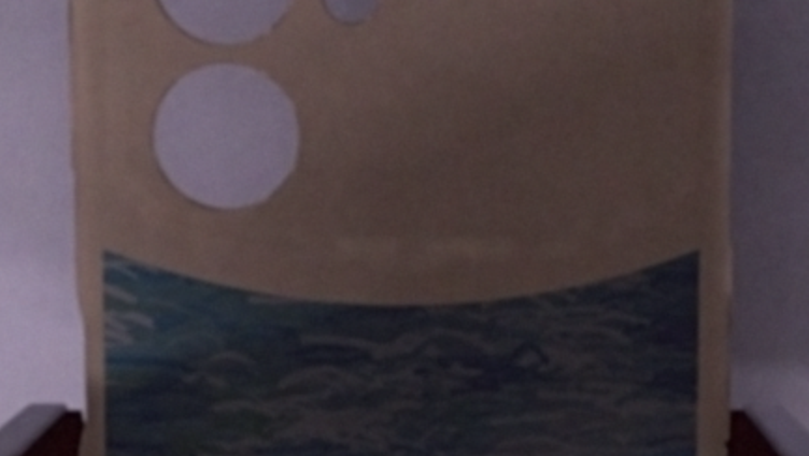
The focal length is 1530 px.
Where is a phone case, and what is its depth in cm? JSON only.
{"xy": [514, 42], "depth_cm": 18.4}
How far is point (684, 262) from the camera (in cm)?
18.7
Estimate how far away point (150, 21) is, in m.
0.18
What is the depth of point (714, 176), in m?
0.19
